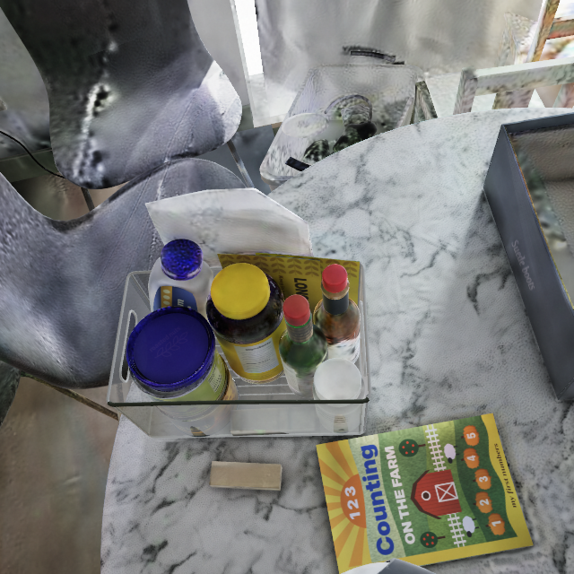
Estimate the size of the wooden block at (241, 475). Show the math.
Actual size ≈ 7.6 cm
Endpoints: (210, 474), (281, 477)
Apparent size = √((281 - 210)² + (477 - 474)²) = 71 px
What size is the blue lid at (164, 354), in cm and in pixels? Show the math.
Actual size ≈ 8.6 cm
Endpoints: (139, 380), (203, 315)
Apparent size = √((203 - 139)² + (380 - 315)²) = 91 px
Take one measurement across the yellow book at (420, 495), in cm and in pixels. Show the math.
Actual size ≈ 19.0 cm
Endpoints: (328, 512), (512, 479)
Apparent size = √((512 - 328)² + (512 - 479)²) = 187 px
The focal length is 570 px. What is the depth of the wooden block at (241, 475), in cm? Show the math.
Depth = focal length · actual size / apparent size = 570 · 7.6 / 71 = 61.0 cm
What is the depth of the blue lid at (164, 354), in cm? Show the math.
Depth = focal length · actual size / apparent size = 570 · 8.6 / 91 = 53.9 cm
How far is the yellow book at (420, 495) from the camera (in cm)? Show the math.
Depth = focal length · actual size / apparent size = 570 · 19.0 / 187 = 57.9 cm
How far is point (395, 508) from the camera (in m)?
0.581
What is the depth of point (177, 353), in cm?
55.5
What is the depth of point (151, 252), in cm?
115.5
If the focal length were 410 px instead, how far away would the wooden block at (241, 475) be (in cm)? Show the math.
Depth = focal length · actual size / apparent size = 410 · 7.6 / 71 = 43.9 cm
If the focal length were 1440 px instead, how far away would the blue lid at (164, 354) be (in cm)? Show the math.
Depth = focal length · actual size / apparent size = 1440 · 8.6 / 91 = 136.1 cm
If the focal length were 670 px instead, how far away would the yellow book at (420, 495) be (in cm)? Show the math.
Depth = focal length · actual size / apparent size = 670 · 19.0 / 187 = 68.1 cm
